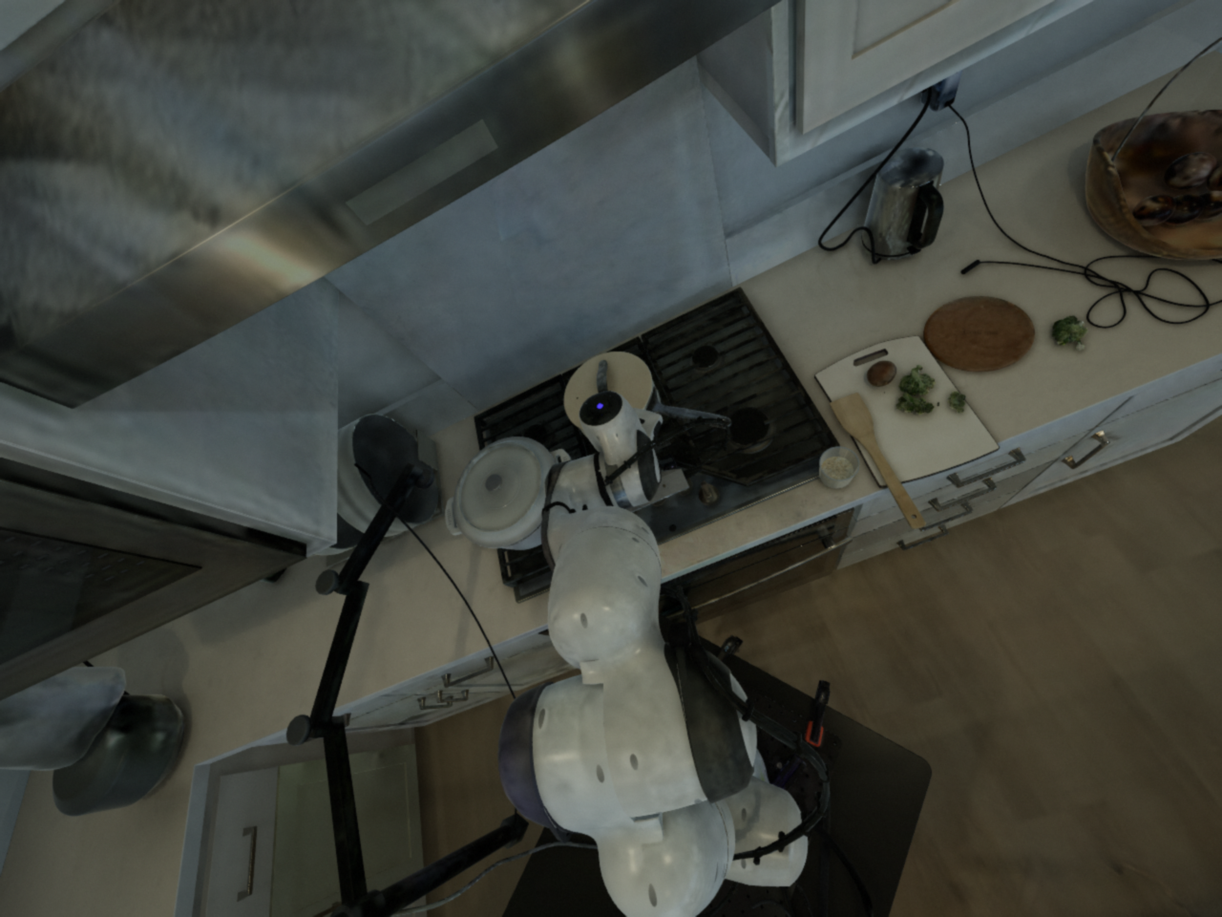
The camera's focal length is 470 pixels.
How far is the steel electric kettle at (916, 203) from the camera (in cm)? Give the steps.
Physical size ≈ 14.9 cm
Opposite edges: (872, 193), (943, 210)
Size in the image = √((943 - 872)² + (210 - 193)²) = 73 px
Distance = focal length × physical size / size in the image = 470 × 14.9 / 73 = 95.9 cm
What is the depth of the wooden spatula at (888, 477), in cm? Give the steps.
Physical size ≈ 29.6 cm
Opposite edges: (843, 397), (918, 529)
Size in the image = √((918 - 843)² + (529 - 397)²) = 152 px
Distance = focal length × physical size / size in the image = 470 × 29.6 / 152 = 91.5 cm
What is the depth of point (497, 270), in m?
0.992
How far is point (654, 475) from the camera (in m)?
0.700
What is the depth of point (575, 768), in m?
0.357
